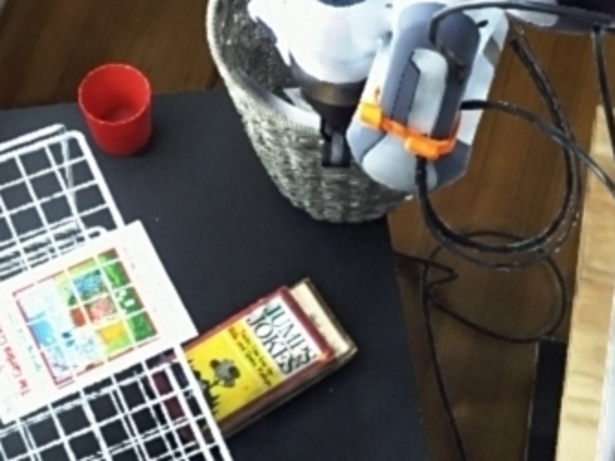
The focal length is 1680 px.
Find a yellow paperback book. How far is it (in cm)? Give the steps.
Position in the image: (278, 351)
Opposite edges: (232, 317), (280, 398)
Size in the image = sqrt((280 - 232)**2 + (398 - 317)**2) = 94 px
True size ~ 10.5 cm
Depth = focal length * true size / size in the image = 1680 * 10.5 / 94 = 187.7 cm
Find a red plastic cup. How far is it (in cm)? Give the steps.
Position in the image: (129, 129)
Opposite edges: (114, 64), (114, 153)
Size in the image = 153 - 64 = 89 px
True size ~ 10.1 cm
Depth = focal length * true size / size in the image = 1680 * 10.1 / 89 = 190.7 cm
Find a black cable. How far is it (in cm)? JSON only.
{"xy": [428, 326], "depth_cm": 233.1}
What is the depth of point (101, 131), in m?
1.84
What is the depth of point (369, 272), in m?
1.87
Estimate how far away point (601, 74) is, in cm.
100.7
